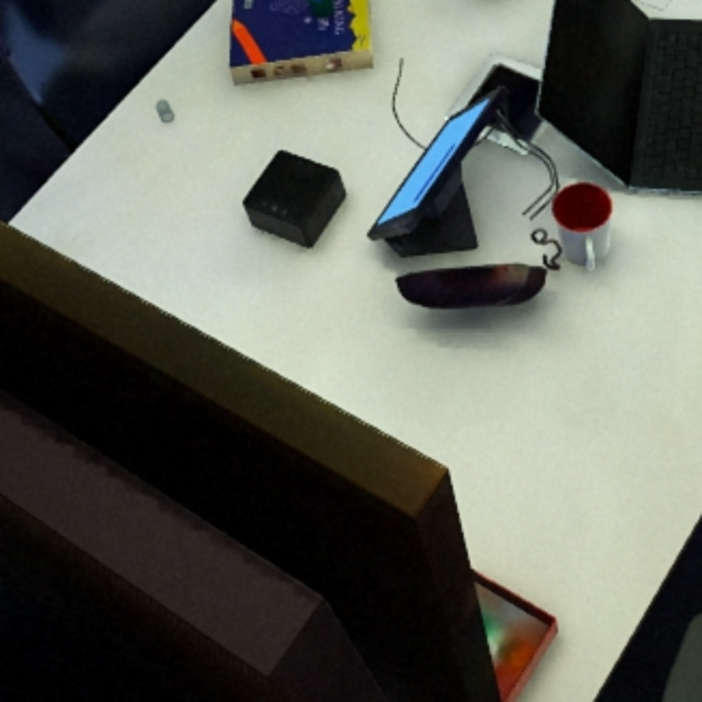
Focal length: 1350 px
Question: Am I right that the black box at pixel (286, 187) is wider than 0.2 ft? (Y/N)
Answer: Y.

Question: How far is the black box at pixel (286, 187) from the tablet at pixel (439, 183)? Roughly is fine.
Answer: Around 1 ft.

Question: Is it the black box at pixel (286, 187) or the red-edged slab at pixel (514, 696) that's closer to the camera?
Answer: The red-edged slab.

